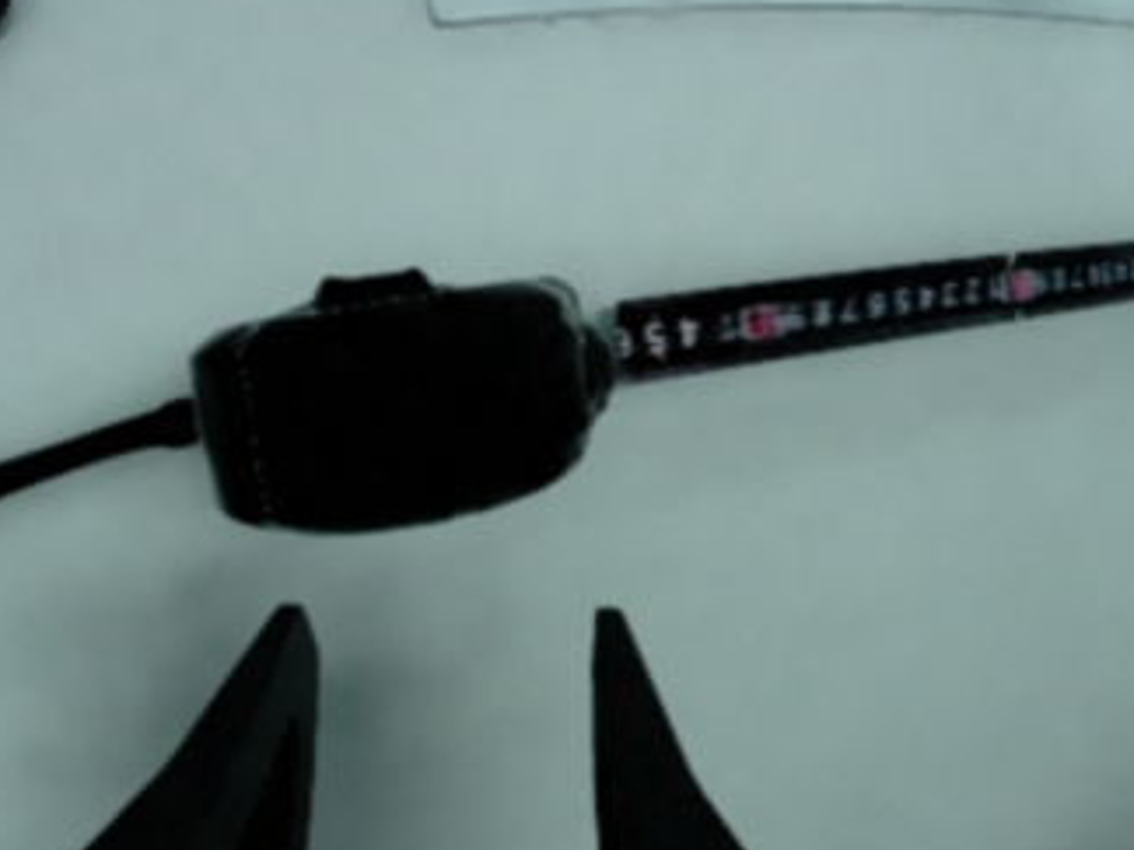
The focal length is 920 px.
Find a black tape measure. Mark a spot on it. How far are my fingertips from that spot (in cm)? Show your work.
Where the fingertips would meet: at (450, 631), depth ≈ 12.4 cm
Black tape measure: at (334, 414), depth ≈ 15.5 cm
Ahead = object depth − fingertip depth = 15.5 − 12.4 = 3.1 cm
Right of the fingertips ≈ -2.3 cm
Down from the fingertips ≈ -3.0 cm
Straight-line distance = √(ahead² + right² + down²) = √(3.1² + (-2.3)² + (-3.0)²) = 4.9 cm
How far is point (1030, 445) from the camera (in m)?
0.300
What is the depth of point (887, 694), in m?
0.297
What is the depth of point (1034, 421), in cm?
29.9
